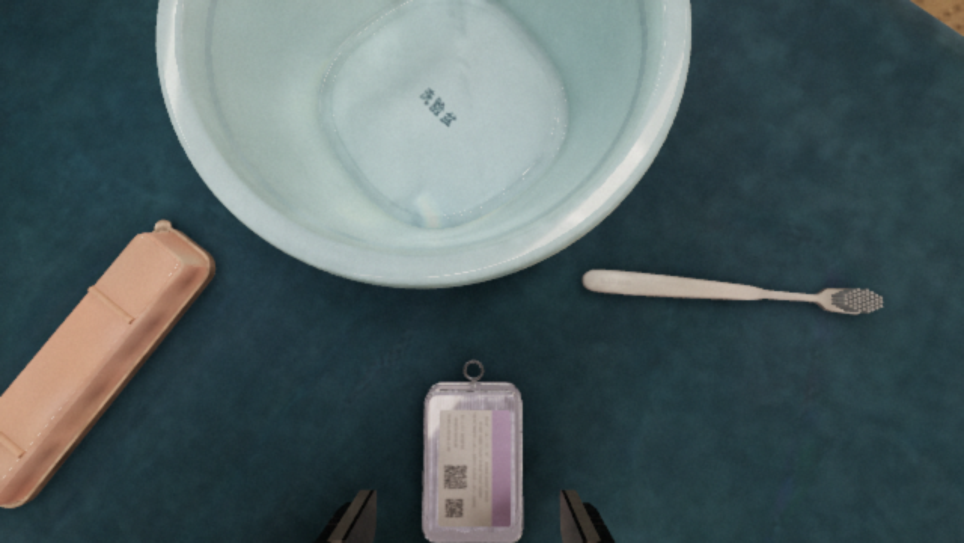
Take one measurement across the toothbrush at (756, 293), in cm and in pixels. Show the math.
Real size ≈ 18.5 cm
Edge pixels: (581, 280), (877, 303)
Apparent size = √((877 − 581)² + (303 − 280)²) = 297 px
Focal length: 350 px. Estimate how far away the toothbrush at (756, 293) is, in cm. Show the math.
Distance = focal length × real size / apparent size = 350 × 18.5 / 297 = 21.8 cm
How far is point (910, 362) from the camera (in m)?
0.229
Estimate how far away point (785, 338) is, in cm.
23.1
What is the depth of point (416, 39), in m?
0.247
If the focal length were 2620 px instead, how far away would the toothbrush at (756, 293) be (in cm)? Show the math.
Distance = focal length × real size / apparent size = 2620 × 18.5 / 297 = 163.2 cm
